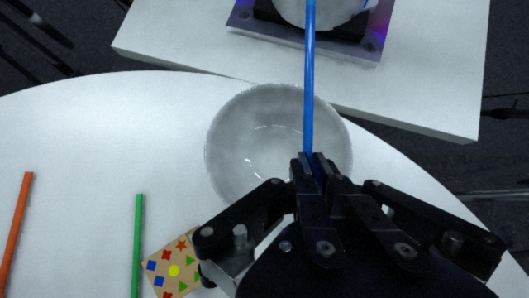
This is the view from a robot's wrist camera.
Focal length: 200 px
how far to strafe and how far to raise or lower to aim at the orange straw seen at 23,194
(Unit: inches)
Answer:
left 14.3, down 3.4
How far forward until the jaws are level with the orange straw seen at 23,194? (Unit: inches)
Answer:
2.8
